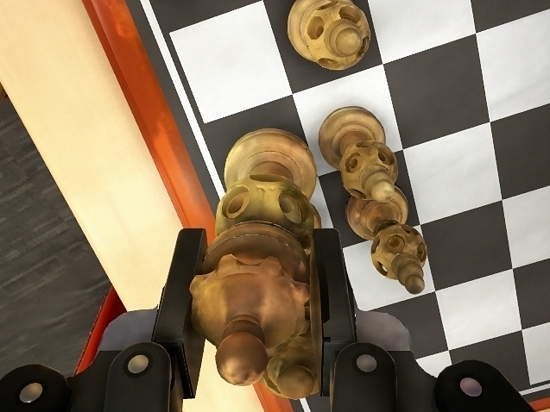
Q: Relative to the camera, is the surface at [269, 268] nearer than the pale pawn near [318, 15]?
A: yes
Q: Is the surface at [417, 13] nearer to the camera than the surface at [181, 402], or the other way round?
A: surface at [181, 402]
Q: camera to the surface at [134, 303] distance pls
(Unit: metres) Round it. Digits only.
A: 0.28
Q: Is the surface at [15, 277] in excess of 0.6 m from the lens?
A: yes
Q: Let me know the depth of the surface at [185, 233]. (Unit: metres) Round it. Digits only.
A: 0.13
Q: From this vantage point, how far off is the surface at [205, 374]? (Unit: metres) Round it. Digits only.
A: 0.30
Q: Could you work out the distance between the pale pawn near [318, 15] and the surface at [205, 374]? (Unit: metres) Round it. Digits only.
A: 0.22
